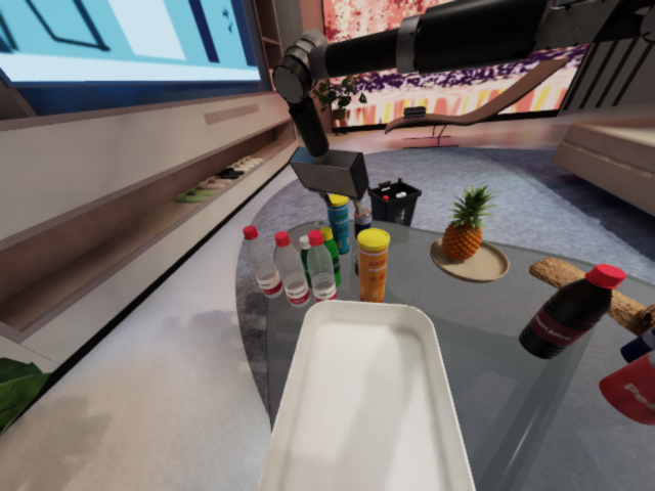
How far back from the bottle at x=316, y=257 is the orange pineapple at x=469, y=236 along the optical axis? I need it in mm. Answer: 113 millimeters.
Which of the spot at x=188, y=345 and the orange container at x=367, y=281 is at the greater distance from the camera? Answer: The spot at x=188, y=345.
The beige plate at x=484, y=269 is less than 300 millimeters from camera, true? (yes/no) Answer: No.
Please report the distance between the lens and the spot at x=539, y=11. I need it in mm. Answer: 164 millimeters.
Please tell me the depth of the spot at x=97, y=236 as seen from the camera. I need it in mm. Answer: 1220 millimeters.
